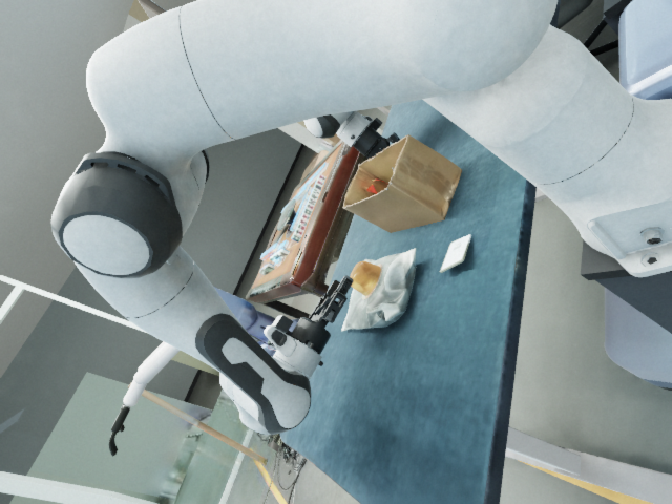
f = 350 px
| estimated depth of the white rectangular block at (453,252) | 26.1in |
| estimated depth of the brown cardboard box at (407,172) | 28.4in |
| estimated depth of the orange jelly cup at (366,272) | 30.0in |
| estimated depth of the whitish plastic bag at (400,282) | 28.4in |
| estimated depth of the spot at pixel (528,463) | 42.8in |
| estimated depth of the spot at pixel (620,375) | 39.3in |
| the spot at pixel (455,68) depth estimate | 8.3in |
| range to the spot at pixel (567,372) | 44.3in |
